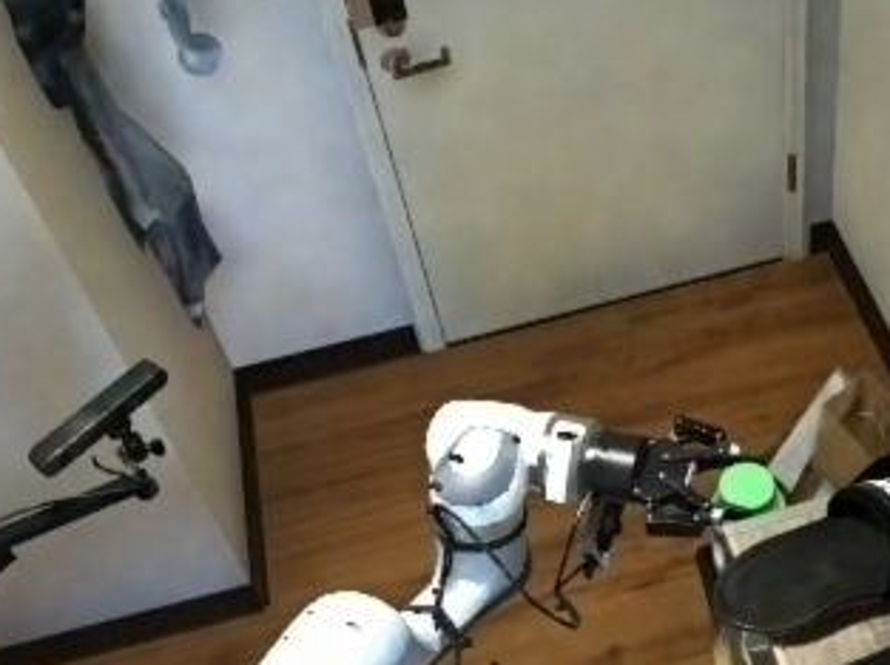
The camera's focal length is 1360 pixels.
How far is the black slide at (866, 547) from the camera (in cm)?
122.2
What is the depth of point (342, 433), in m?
3.223
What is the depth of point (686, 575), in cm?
286.3
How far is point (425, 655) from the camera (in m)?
1.302
